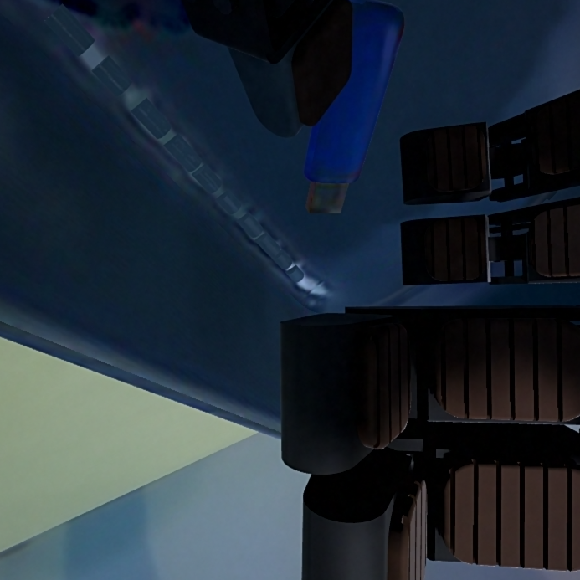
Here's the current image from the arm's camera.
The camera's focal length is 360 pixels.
Input: Give me the direct distance from the surface at (x=551, y=42) to the surface at (x=304, y=105). Reply in plain English.
Output: ~9.5 centimetres
Input: How far does the camera sit from the surface at (x=304, y=105)? Reply in plain English.
Output: I'd say 7.6 centimetres.
Input: Tell me the distance between the camera and the surface at (x=551, y=42). Reply in plain English.
Output: The surface at (x=551, y=42) sits about 11.1 centimetres away.
Input: distance from camera to the surface at (x=85, y=296)? Reply in plain English.
Output: 6.4 centimetres.
Input: How far is the surface at (x=267, y=47) from me, looking through this camera? Reply in plain English.
Output: About 6.0 centimetres from the camera.
Input: what is distance of the surface at (x=17, y=179) to the camera
Reply in plain English.
Output: That's 6.2 centimetres.
